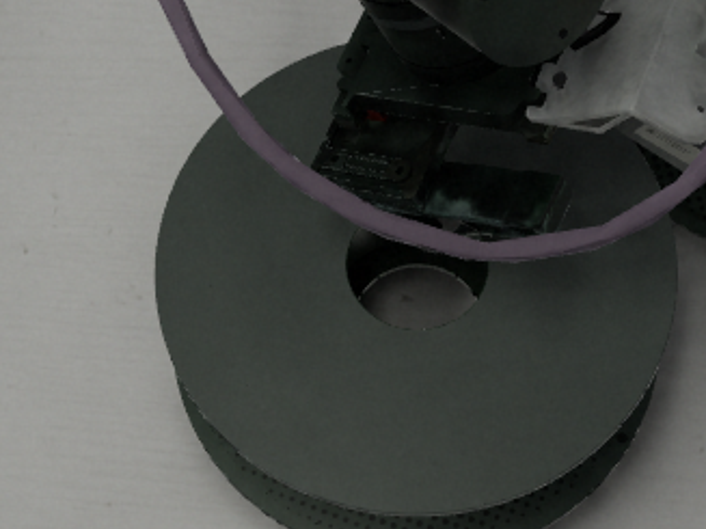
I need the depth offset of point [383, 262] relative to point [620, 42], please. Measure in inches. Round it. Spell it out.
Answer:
seven inches
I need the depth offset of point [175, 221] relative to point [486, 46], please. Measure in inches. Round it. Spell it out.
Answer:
seven inches
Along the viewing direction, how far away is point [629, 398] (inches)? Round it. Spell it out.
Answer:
thirty-two inches
